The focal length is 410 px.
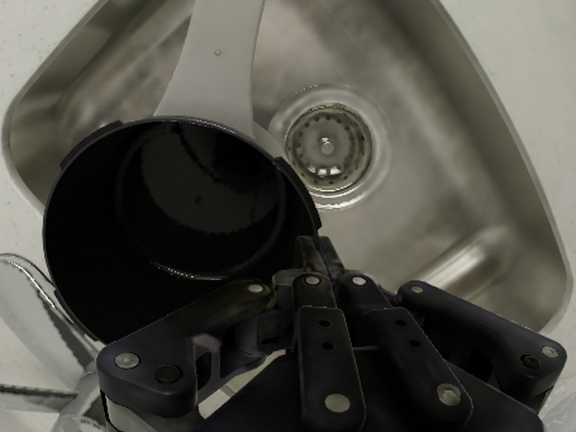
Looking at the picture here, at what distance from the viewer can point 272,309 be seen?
0.393 ft

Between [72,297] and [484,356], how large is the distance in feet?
0.543

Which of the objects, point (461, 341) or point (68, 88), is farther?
point (68, 88)

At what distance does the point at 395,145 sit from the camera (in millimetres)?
377

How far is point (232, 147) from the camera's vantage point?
0.704 feet

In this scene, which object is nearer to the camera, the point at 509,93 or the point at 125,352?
the point at 125,352

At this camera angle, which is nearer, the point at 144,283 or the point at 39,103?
the point at 144,283

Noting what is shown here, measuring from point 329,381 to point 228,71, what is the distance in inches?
4.10

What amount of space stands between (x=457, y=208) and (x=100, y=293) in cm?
34.7

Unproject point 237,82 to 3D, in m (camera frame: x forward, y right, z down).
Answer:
(0.137, -0.017, -0.046)

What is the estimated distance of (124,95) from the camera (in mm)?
345

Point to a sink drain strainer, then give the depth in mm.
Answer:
(332, 138), 406 mm

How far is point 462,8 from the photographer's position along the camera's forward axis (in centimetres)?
19.6

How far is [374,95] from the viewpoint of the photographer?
0.359 meters

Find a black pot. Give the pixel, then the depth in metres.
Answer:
[138,204], 0.222 metres

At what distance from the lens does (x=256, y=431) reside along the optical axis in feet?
0.236

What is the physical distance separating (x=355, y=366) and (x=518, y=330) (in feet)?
0.189

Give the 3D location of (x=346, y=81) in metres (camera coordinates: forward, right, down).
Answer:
(0.354, 0.054, -0.118)

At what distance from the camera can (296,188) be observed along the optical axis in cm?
14.6
